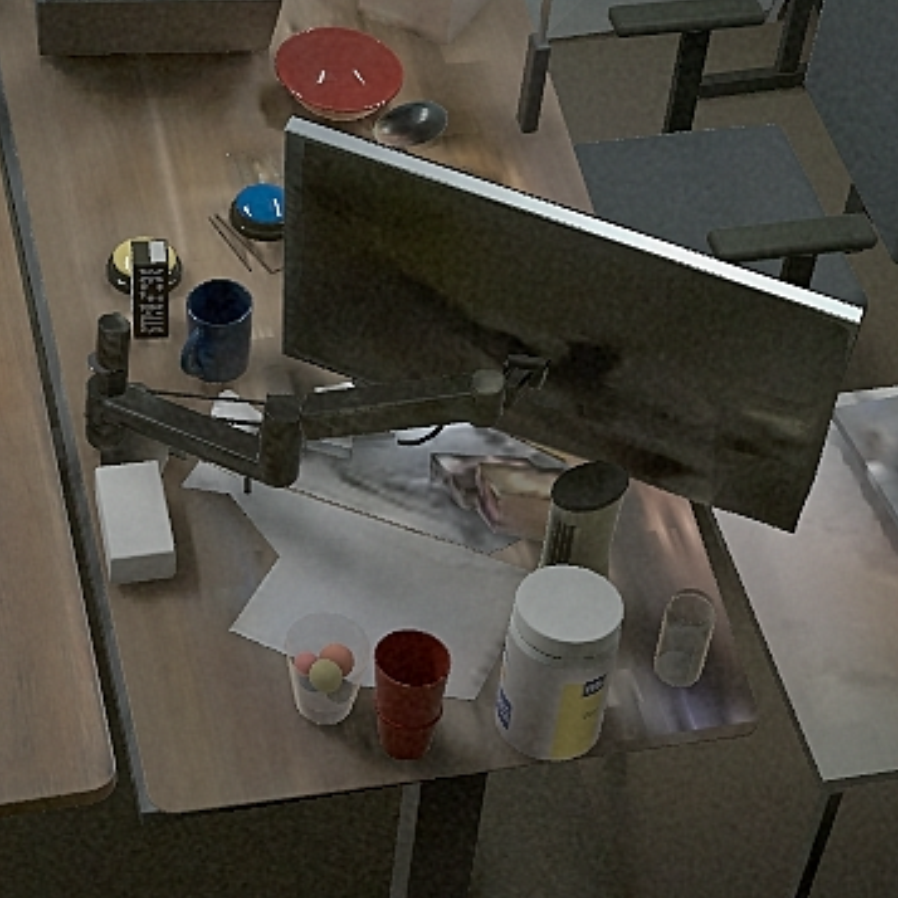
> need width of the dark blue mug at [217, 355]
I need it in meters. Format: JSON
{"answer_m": 0.08}
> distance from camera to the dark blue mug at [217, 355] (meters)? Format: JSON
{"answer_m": 3.09}
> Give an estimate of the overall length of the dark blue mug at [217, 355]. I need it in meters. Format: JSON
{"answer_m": 0.13}
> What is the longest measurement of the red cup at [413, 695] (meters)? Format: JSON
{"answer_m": 0.14}
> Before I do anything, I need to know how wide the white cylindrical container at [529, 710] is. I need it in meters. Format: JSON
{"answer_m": 0.12}
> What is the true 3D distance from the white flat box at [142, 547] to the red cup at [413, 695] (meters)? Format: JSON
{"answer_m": 0.39}
